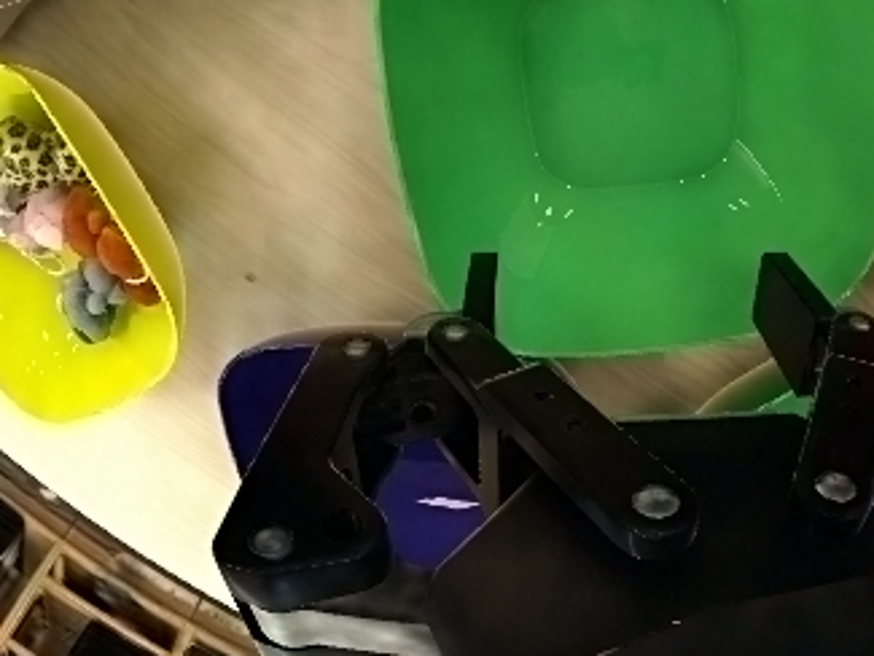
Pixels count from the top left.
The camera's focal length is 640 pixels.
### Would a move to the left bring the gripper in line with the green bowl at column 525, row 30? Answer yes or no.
Yes

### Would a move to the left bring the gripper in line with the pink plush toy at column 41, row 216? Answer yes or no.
Yes

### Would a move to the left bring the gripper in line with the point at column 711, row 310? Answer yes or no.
No

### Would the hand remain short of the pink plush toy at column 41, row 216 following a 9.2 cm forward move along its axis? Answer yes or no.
Yes

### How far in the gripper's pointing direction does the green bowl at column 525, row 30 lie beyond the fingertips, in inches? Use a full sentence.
To be level with the green bowl at column 525, row 30, the gripper must still advance 5.9 in.

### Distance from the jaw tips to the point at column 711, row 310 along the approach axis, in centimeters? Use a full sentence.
Measured along the approach axis, the fingertips are short of the point at column 711, row 310 by 8.7 cm.

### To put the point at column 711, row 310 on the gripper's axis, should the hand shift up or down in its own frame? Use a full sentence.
In the gripper frame, the vertical direction toward the point at column 711, row 310 is down.

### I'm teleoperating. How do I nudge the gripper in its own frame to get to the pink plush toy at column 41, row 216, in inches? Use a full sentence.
In the gripper's frame, the offset from the fingertips to the pink plush toy at column 41, row 216 is 12.1 in left, 1.2 in down and 5.0 in forward.

